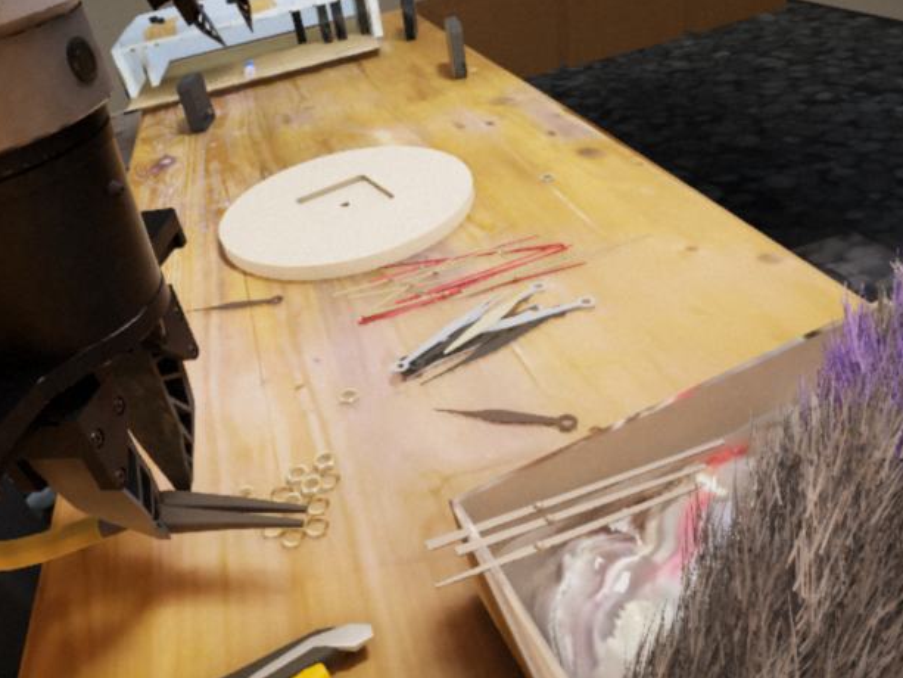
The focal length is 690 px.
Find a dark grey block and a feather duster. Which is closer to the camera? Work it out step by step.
Dark grey block: at (457, 61), depth ≈ 76.6 cm
Feather duster: at (799, 666), depth ≈ 13.9 cm
Depths: 13.9 < 76.6
Closer to the camera: feather duster
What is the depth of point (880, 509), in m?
0.149
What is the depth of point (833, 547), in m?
0.150
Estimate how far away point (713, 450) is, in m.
0.258
